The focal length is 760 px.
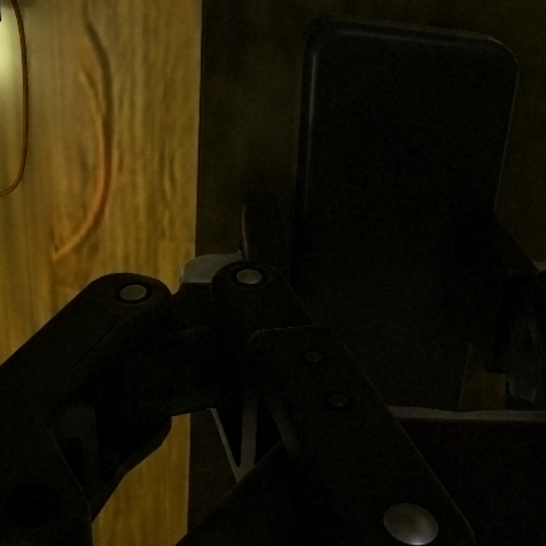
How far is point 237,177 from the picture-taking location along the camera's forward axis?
0.18 meters

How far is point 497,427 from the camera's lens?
0.321ft

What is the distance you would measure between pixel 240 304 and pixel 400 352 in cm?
6.4

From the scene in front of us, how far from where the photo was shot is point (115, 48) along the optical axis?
0.90 meters

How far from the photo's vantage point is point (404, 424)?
0.318 ft

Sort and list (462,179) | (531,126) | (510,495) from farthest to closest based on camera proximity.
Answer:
1. (531,126)
2. (462,179)
3. (510,495)

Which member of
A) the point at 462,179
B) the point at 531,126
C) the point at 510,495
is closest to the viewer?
the point at 510,495

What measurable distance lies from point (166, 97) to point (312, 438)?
0.89 m

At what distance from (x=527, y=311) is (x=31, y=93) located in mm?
898

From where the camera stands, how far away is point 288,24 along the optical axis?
0.17 meters

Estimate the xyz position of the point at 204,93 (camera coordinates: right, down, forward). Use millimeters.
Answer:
(-16, -41, 172)

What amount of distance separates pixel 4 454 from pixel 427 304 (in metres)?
0.10

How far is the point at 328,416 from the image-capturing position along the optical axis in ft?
0.28

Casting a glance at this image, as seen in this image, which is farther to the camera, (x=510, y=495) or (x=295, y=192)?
(x=295, y=192)

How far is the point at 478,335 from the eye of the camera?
0.489 ft

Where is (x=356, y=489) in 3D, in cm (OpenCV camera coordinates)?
(0.8, 2.1, 7.7)

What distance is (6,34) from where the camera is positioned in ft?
2.92

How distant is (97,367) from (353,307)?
0.07 meters

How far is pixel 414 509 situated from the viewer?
7.4 centimetres

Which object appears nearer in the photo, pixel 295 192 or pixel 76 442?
pixel 76 442

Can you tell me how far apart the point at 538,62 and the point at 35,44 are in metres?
0.84

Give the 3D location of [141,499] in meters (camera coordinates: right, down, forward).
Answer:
(-0.210, 0.358, 1.224)

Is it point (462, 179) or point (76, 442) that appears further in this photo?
point (462, 179)
